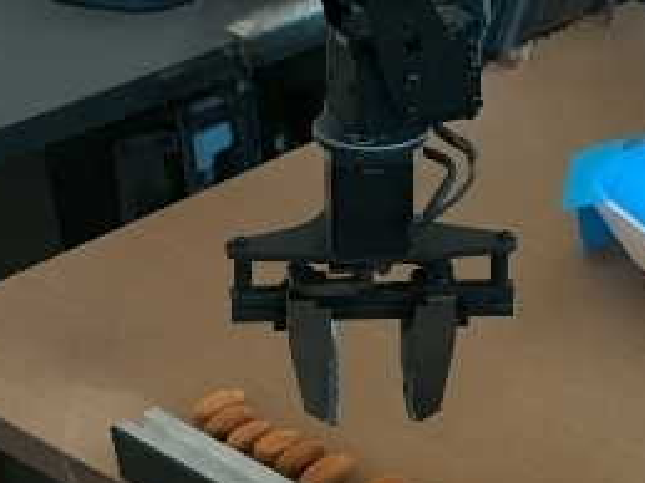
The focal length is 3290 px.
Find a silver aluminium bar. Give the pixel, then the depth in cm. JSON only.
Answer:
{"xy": [170, 451], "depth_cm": 119.6}

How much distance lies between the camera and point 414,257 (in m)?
1.136

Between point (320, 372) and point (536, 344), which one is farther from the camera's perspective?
point (536, 344)

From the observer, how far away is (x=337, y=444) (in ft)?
4.018

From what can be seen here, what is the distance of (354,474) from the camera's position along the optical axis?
1201 mm

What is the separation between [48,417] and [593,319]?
0.216 m

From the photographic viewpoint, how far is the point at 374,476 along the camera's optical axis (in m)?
1.197

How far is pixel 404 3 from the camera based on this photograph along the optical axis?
3.573ft

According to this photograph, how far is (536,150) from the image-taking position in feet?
4.740

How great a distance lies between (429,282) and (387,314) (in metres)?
0.019

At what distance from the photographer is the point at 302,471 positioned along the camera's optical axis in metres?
1.210

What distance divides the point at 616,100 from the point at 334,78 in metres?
0.385

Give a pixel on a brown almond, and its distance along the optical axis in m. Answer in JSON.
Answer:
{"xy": [300, 456], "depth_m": 1.205}

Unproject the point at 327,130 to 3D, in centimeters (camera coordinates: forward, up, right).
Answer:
(112.2, 3.8, 0.2)

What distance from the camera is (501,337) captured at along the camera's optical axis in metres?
1.284

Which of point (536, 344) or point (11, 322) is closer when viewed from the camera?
point (536, 344)

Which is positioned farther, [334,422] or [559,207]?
[559,207]

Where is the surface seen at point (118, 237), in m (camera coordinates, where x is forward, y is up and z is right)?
(1.433, 0.002, -0.089)

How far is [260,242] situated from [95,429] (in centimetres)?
15.8
